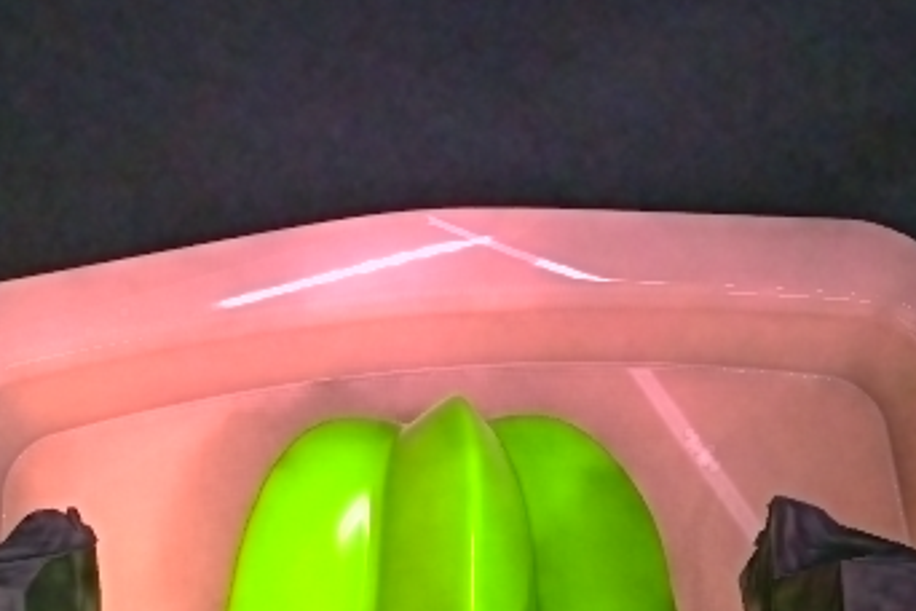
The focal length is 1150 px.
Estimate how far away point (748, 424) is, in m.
0.162
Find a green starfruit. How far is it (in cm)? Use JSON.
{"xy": [502, 542], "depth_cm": 11.5}
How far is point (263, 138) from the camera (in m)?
0.176
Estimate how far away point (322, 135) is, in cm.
17.6
